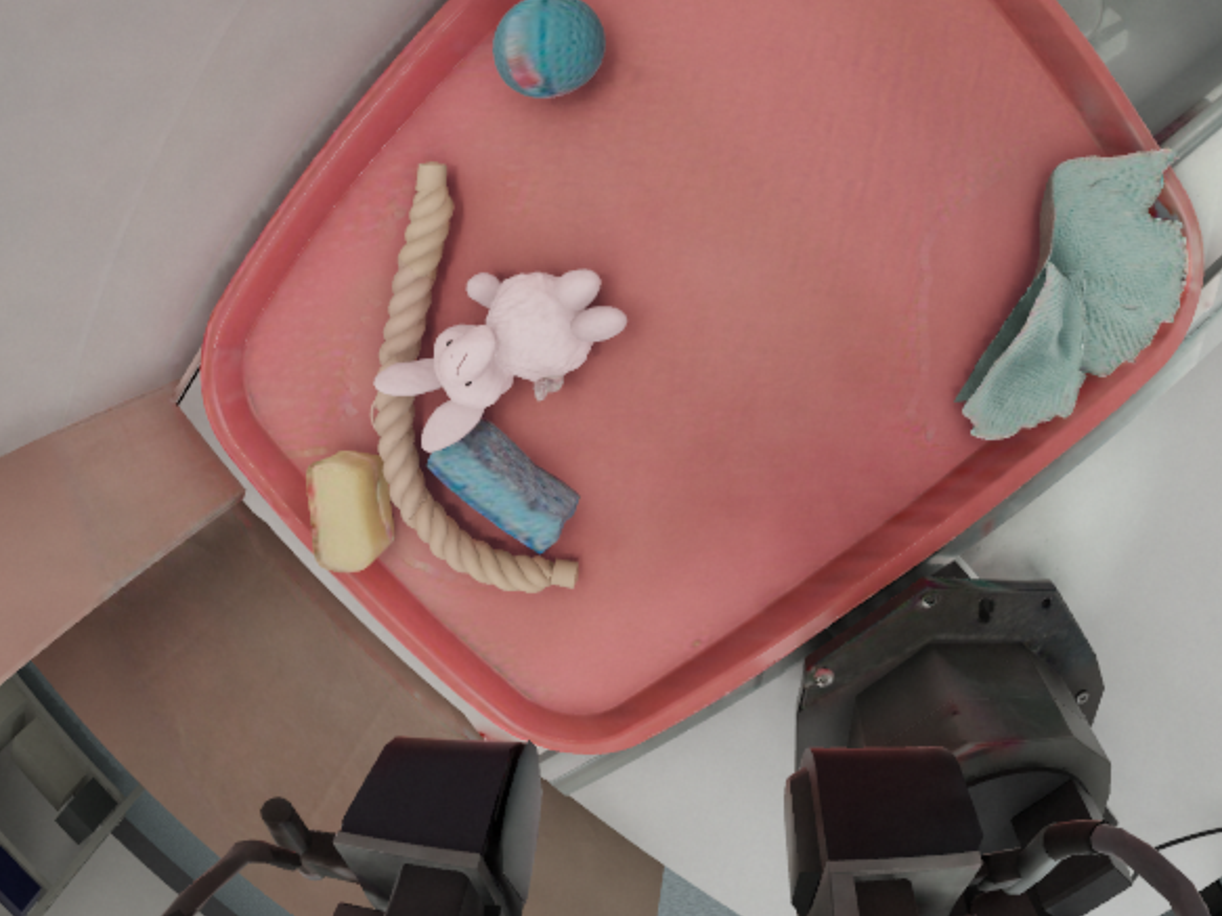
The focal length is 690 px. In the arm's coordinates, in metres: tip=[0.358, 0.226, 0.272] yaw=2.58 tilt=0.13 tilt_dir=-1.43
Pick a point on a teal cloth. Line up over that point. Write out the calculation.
Teal cloth: at (1118, 307)
Spot straight below the gripper: (712, 447)
Offset right in the picture ≈ 0.170 m
Offset up in the picture ≈ 0.069 m
Picture right, in the arm's axes = (cos(yaw), sin(yaw)) = (cos(2.58), sin(2.58)) = (-0.846, 0.533)
Picture up, in the arm's axes = (-sin(yaw), cos(yaw)) = (-0.533, -0.846)
Move = offset right × picture right + offset up × picture up = 0.170 × (-0.846, 0.533) + 0.069 × (-0.533, -0.846) = (-0.181, 0.032) m
Target = tip + move = (0.358, 0.226) + (-0.181, 0.032) = (0.177, 0.258) m
Length of the move = √((-0.181)² + 0.032²) = 0.184 m
Lined up before moving (within 0.02 m)? 0.184 ≥ 0.02, so no
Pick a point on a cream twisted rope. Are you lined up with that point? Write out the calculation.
Cream twisted rope: at (401, 422)
Spot straight below the gripper: (712, 447)
Offset right in the picture ≈ -0.133 m
Offset up in the picture ≈ 0.013 m
Picture right, in the arm's axes = (cos(yaw), sin(yaw)) = (cos(2.58), sin(2.58)) = (-0.846, 0.533)
Picture up, in the arm's axes = (-sin(yaw), cos(yaw)) = (-0.533, -0.846)
Move = offset right × picture right + offset up × picture up = -0.133 × (-0.846, 0.533) + 0.013 × (-0.533, -0.846) = (0.106, -0.082) m
Target = tip + move = (0.358, 0.226) + (0.106, -0.082) = (0.464, 0.144) m
Length of the move = √(0.106² + (-0.082)²) = 0.134 m
Lined up (within 0.02 m)? 0.134 ≥ 0.02, so no
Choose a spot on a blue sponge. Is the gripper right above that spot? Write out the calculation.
Blue sponge: at (470, 464)
Spot straight below the gripper: (712, 447)
Offset right in the picture ≈ -0.100 m
Offset up in the picture ≈ -0.004 m
Picture right, in the arm's axes = (cos(yaw), sin(yaw)) = (cos(2.58), sin(2.58)) = (-0.846, 0.533)
Picture up, in the arm's axes = (-sin(yaw), cos(yaw)) = (-0.533, -0.846)
Move = offset right × picture right + offset up × picture up = -0.100 × (-0.846, 0.533) + (-0.004) × (-0.533, -0.846) = (0.087, -0.050) m
Target = tip + move = (0.358, 0.226) + (0.087, -0.050) = (0.445, 0.176) m
Length of the move = √(0.087² + (-0.050)²) = 0.100 m
Lined up (within 0.02 m)? 0.100 ≥ 0.02, so no
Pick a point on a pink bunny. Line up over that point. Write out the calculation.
Pink bunny: at (472, 359)
Spot straight below the gripper: (712, 447)
Offset right in the picture ≈ -0.085 m
Offset up in the picture ≈ 0.046 m
Picture right, in the arm's axes = (cos(yaw), sin(yaw)) = (cos(2.58), sin(2.58)) = (-0.846, 0.533)
Picture up, in the arm's axes = (-sin(yaw), cos(yaw)) = (-0.533, -0.846)
Move = offset right × picture right + offset up × picture up = -0.085 × (-0.846, 0.533) + 0.046 × (-0.533, -0.846) = (0.047, -0.084) m
Target = tip + move = (0.358, 0.226) + (0.047, -0.084) = (0.405, 0.142) m
Length of the move = √(0.047² + (-0.084)²) = 0.096 m
Lined up before moving (within 0.02 m)? 0.096 ≥ 0.02, so no
